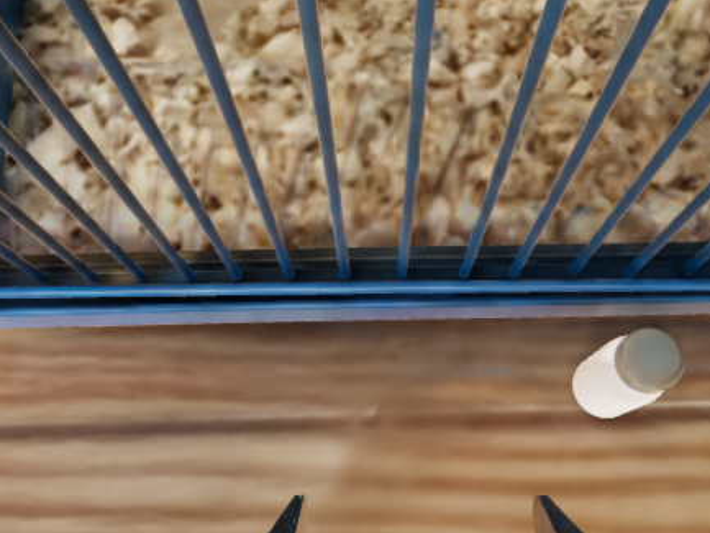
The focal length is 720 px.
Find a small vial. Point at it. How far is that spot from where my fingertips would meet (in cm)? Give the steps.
Where the fingertips would meet: at (419, 502), depth ≈ 14.6 cm
Small vial: at (597, 381), depth ≈ 23.5 cm
Ahead = object depth - fingertip depth = 23.5 - 14.6 = 8.9 cm
Right of the fingertips ≈ 6.3 cm
Down from the fingertips ≈ -1.4 cm
Total distance = √(ahead² + right² + down²) = √(8.9² + 6.3² + (-1.4)²) = 11.0 cm
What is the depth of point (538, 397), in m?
0.265
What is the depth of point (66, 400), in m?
0.266
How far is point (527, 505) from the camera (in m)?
0.254
